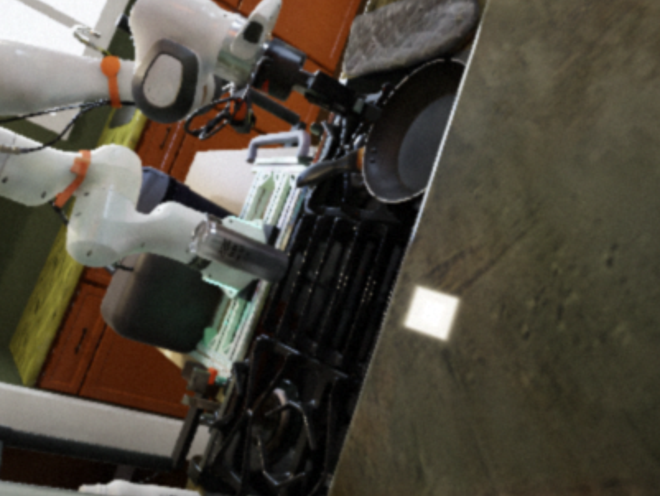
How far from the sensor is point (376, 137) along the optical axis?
0.847 m

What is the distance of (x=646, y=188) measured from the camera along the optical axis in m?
0.409

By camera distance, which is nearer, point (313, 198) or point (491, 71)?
point (491, 71)

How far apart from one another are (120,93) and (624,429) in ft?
2.649

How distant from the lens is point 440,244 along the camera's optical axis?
0.547m

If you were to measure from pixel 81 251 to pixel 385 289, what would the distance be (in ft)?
1.858

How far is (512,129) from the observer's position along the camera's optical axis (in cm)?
52.4

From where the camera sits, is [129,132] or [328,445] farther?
[129,132]

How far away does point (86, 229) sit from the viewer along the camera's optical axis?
41.77 inches

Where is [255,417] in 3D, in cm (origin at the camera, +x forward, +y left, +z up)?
(91.2, 11.2, -25.3)

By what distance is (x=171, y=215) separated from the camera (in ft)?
3.851

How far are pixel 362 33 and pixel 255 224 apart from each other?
483 millimetres

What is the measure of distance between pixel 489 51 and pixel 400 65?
0.427m

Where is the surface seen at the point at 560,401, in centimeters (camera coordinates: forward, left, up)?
(40.7, -15.3, -10.1)

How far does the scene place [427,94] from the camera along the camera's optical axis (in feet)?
2.683

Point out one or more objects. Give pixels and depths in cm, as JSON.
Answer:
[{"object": "gray quilted oven mitt", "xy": [390, 32], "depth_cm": 104.2}, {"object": "grate", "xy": [357, 249], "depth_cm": 85.9}]

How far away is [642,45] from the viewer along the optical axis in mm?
448

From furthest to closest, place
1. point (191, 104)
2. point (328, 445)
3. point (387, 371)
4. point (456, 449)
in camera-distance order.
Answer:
point (191, 104) → point (328, 445) → point (387, 371) → point (456, 449)
